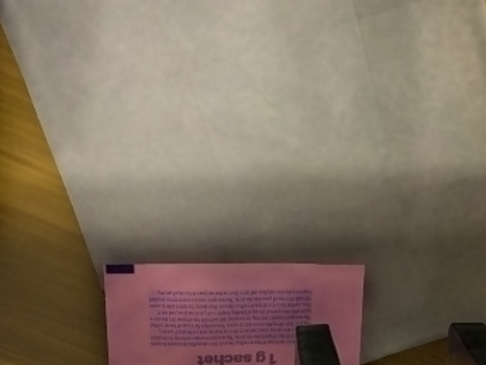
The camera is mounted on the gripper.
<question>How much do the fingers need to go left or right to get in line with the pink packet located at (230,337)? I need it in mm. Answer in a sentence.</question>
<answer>Compared with the fingertips, the pink packet located at (230,337) sits off to the side by 34 mm left.</answer>
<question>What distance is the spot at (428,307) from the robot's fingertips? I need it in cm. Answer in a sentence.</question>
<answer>The gap between the jaw tips and the spot at (428,307) is about 3.1 cm.</answer>
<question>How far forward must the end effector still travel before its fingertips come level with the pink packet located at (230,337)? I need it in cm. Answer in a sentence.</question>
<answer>The fingertips would come level with the pink packet located at (230,337) after a forward move of 2.4 cm.</answer>
